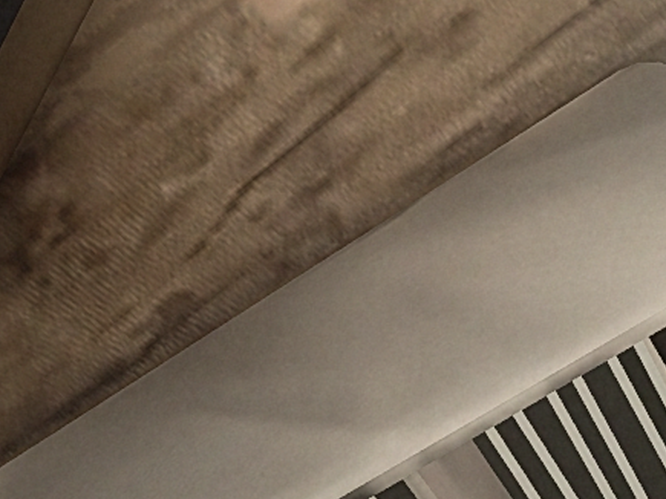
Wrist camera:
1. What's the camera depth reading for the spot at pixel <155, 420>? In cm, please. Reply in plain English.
The camera is 17.7 cm from the spot at pixel <155, 420>.
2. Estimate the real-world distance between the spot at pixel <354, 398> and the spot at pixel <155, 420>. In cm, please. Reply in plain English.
roughly 5.8 cm
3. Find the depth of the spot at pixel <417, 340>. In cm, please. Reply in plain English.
About 13.7 cm from the camera.
